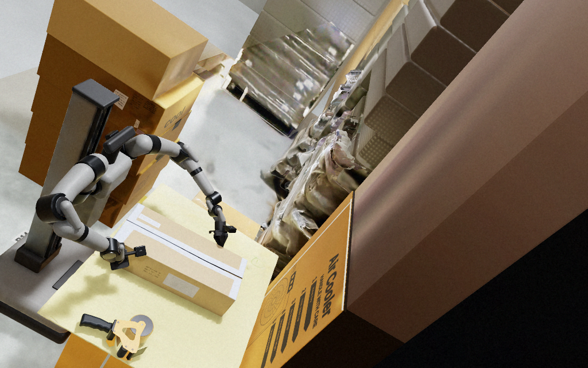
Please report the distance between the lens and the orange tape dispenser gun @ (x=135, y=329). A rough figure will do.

Close to 1.6 metres.

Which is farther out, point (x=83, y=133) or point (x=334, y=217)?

I think point (x=334, y=217).

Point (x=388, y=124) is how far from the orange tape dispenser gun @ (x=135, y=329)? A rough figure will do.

That's roughly 1.5 metres.

